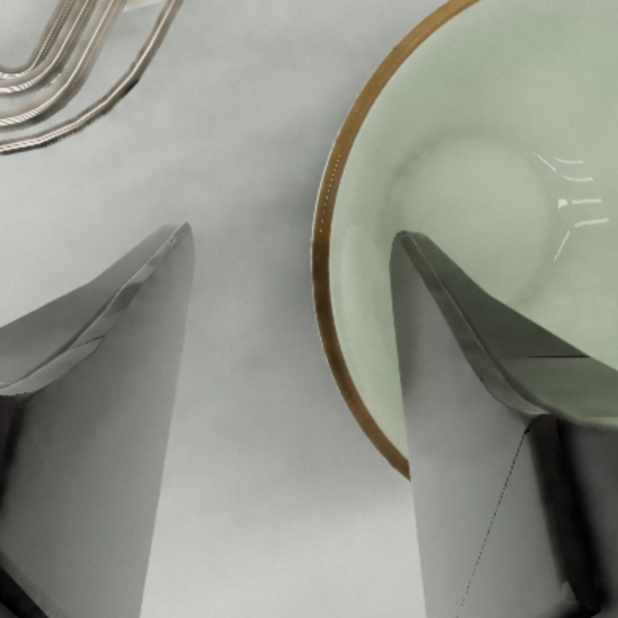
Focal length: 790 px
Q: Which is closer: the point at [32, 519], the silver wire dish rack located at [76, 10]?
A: The point at [32, 519]
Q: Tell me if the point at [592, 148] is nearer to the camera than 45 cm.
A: Yep
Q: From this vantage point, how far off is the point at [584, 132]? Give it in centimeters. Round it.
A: 21 cm
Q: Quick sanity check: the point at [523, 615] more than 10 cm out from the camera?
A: Nope
